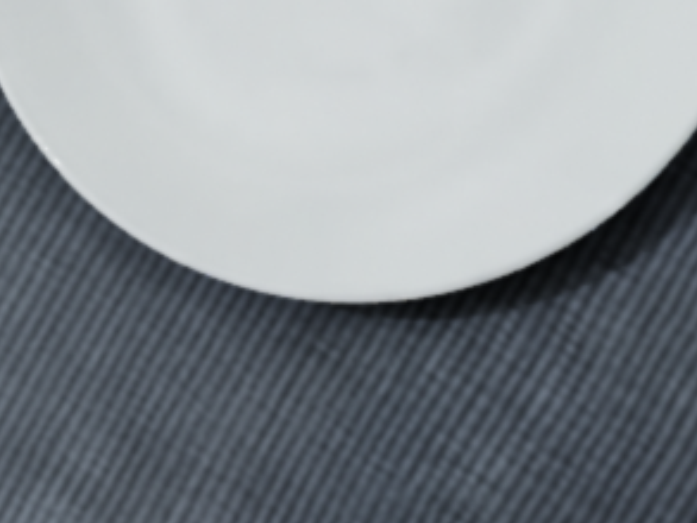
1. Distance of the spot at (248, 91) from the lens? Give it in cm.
11.9 centimeters
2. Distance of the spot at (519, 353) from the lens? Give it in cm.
10.6 centimeters
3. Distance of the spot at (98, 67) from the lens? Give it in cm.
12.3 centimeters
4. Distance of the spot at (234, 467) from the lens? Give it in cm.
11.5 centimeters
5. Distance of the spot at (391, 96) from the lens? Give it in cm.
11.3 centimeters
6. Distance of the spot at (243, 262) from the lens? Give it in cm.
10.9 centimeters
